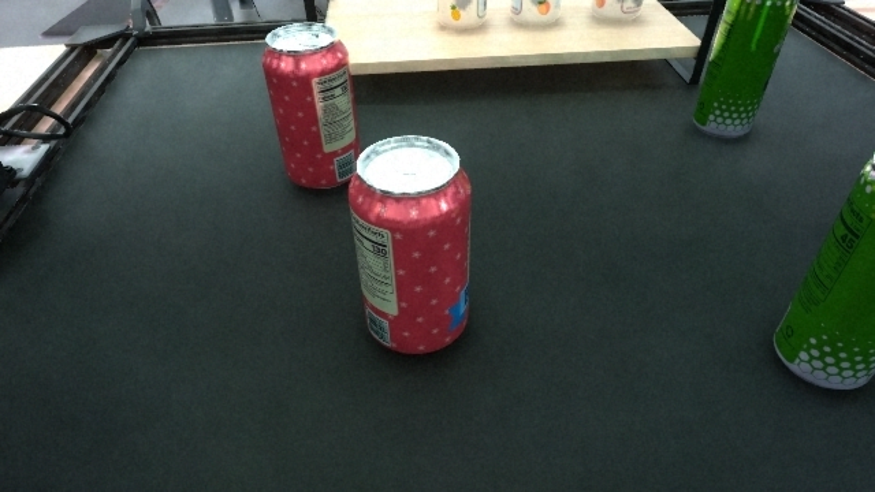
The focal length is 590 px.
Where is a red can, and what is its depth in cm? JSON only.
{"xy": [327, 105], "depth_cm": 44.5}
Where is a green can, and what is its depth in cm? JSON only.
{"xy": [762, 29], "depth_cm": 48.0}
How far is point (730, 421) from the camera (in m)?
0.324
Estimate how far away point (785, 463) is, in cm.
30.5
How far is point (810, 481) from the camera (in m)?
0.297
